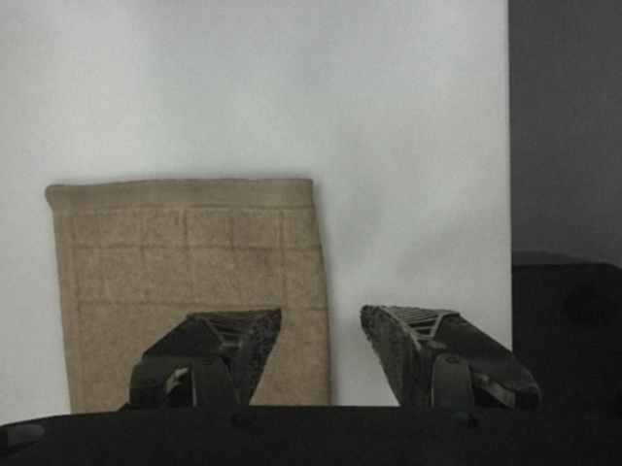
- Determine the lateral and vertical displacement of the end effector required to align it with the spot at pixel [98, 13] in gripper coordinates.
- Left by 13.4 cm and up by 17.4 cm.
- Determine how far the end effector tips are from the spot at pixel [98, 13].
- 22.3 cm.
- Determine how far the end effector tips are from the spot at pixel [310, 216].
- 5.3 cm.
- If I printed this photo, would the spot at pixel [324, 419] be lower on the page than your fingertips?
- Yes.
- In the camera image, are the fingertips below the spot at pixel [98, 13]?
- Yes.
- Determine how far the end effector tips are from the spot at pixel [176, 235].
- 9.7 cm.
